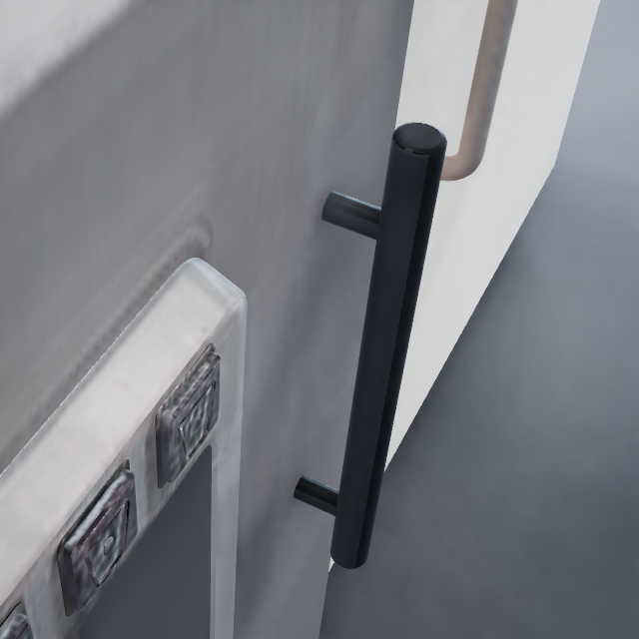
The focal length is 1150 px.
- the spot at [187, 323] depth (from camera): 8.1 inches
- the spot at [182, 497] depth from viewpoint: 10.0 inches
- the spot at [226, 54] observed depth: 7.8 inches
